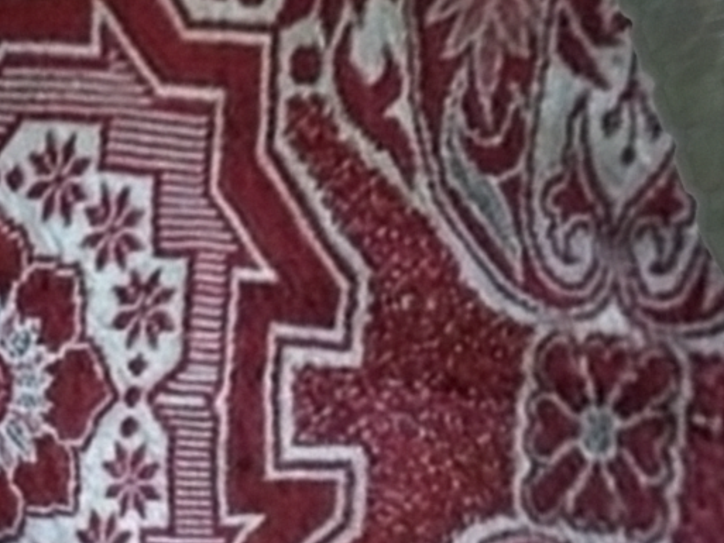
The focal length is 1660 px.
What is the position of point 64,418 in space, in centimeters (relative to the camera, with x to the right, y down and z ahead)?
(-6.0, 3.0, 33.6)

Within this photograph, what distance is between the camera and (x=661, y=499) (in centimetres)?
31.3

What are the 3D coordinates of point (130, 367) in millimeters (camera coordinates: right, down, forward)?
(-47, 19, 334)

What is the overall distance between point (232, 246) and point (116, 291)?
2.5 centimetres

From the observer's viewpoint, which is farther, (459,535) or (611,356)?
(459,535)

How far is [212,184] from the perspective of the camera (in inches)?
13.02

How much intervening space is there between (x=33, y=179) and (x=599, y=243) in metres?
0.112

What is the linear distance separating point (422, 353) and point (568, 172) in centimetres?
4.7

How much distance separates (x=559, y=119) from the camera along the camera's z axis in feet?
1.027

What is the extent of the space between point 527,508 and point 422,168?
0.070 m

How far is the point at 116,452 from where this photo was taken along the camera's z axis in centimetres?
33.8

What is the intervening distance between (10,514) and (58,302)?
4.7 centimetres

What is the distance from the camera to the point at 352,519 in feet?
1.119

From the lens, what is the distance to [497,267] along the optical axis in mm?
322

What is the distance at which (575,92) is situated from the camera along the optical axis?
0.312 meters

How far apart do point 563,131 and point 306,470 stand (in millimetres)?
87

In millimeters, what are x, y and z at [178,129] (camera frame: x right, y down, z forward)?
(-36, -28, 329)

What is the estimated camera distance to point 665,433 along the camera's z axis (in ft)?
1.020

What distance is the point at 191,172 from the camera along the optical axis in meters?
0.330
